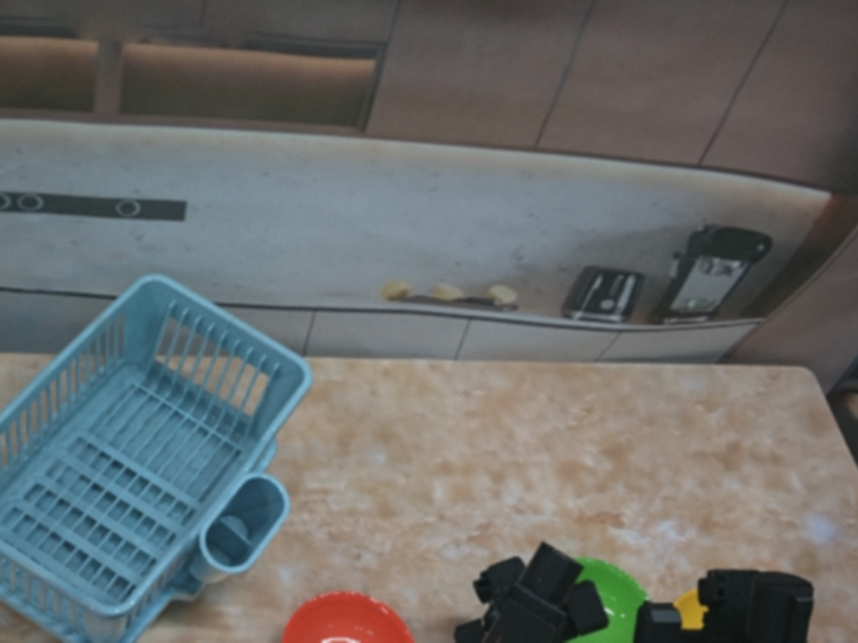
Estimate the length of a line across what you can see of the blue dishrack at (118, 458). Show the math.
Physical size ≈ 46.3 cm
Endpoints: (18, 611), (219, 306)
Apparent size = √((219 − 18)² + (611 − 306)²) = 365 px
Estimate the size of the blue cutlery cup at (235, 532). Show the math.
Physical size ≈ 15.4 cm
Endpoints: (200, 580), (276, 479)
Apparent size = √((276 − 200)² + (580 − 479)²) = 126 px
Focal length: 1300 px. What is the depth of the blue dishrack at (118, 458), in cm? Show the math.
Distance from the camera = focal length × physical size ÷ apparent size = 1300 × 46.3 ÷ 365 = 164.9 cm
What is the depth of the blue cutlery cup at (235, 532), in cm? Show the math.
Distance from the camera = focal length × physical size ÷ apparent size = 1300 × 15.4 ÷ 126 = 158.9 cm
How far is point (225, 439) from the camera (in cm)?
176.1
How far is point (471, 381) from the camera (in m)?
1.980
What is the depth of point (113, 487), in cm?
168.3
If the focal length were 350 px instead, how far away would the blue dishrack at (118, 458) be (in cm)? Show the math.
Distance from the camera = focal length × physical size ÷ apparent size = 350 × 46.3 ÷ 365 = 44.4 cm
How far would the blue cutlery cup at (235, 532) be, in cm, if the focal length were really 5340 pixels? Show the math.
Distance from the camera = focal length × physical size ÷ apparent size = 5340 × 15.4 ÷ 126 = 652.7 cm
